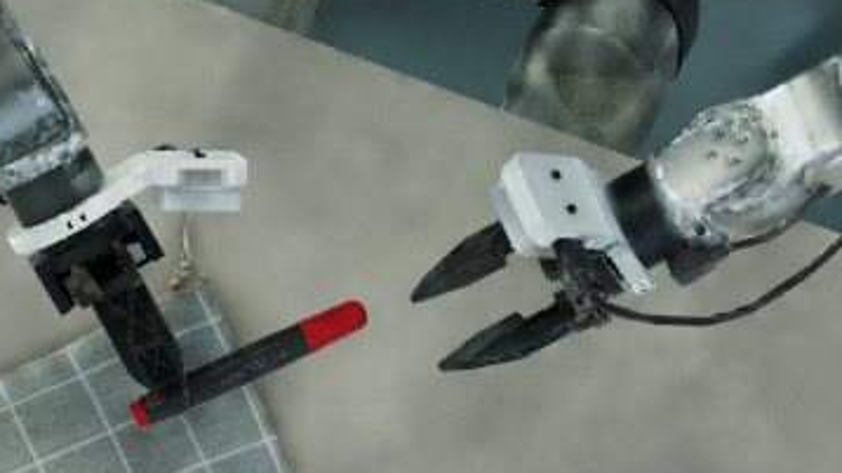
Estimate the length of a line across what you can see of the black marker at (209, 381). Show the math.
True size ≈ 9.6 cm
Endpoints: (134, 416), (305, 337)
Size in the image = sqrt((305 - 134)^2 + (416 - 337)^2) = 188 px
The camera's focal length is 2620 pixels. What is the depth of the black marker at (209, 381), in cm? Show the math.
Depth = focal length * true size / size in the image = 2620 * 9.6 / 188 = 133.8 cm
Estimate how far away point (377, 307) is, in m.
1.46
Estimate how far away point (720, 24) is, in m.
2.36
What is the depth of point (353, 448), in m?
1.43
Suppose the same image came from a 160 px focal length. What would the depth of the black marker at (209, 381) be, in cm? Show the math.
Depth = focal length * true size / size in the image = 160 * 9.6 / 188 = 8.2 cm
